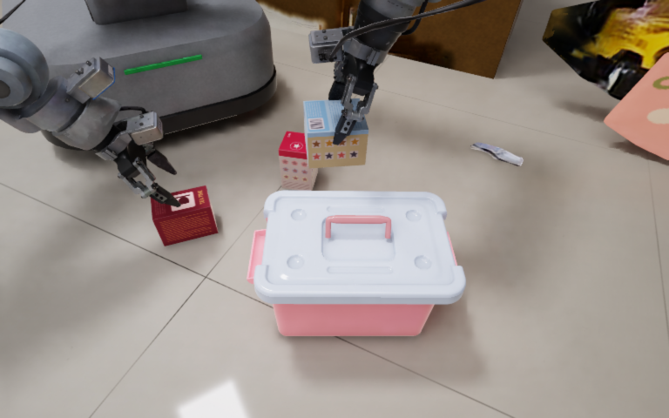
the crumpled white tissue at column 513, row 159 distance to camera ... 99 centimeters
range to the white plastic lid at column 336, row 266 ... 54 centimeters
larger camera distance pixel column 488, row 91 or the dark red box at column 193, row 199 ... Pixel column 488, row 91
